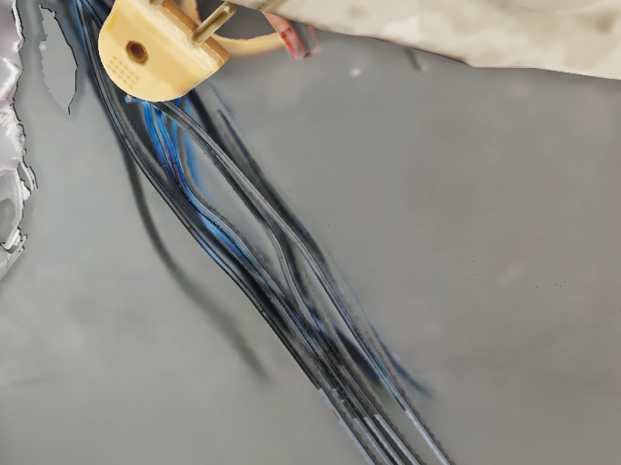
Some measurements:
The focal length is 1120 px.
Depth reading at pixel (54,14)? (in mm) Format: JSON
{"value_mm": 373}
how far away is pixel (205,131) from the camera in this shot
(in mm) Format: JSON
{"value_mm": 375}
Which has the larger distance to the camera, pixel (20,33) or pixel (457,49)? Format: JSON
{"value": "pixel (20,33)"}
Pixel (54,14) and pixel (20,33): distance? (in mm) Format: JSON
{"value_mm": 15}
What's the depth of pixel (125,28) in this frame? (in mm) Format: JSON
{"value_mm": 331}
Work out how far pixel (166,22) is from the camera's viewpoint. (in mm) Format: JSON
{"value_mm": 326}
Estimate how far from the lens pixel (176,119) is. (in mm) Format: JSON
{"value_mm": 369}
